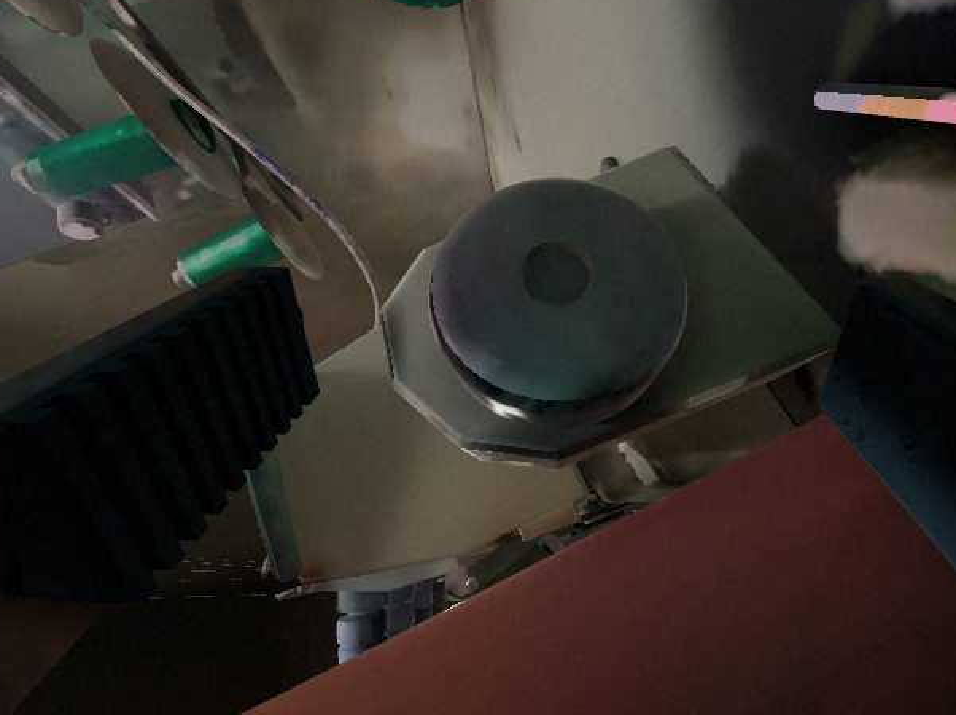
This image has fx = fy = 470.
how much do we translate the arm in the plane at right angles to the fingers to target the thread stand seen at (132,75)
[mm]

Move 281 mm left and 49 mm up to align with the thread stand seen at (132,75).

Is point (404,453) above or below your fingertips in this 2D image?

In the 2D image, point (404,453) is below the fingertips.

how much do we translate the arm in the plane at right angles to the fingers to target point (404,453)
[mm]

Move 68 mm left and 108 mm down to align with point (404,453).

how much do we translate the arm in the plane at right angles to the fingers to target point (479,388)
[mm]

Move 21 mm left and 34 mm down to align with point (479,388).

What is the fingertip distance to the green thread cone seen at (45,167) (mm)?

That's about 438 mm.

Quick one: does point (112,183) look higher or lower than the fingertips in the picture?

In the picture, point (112,183) appears higher than the fingertips.

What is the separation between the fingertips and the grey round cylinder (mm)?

About 56 mm from the grey round cylinder.

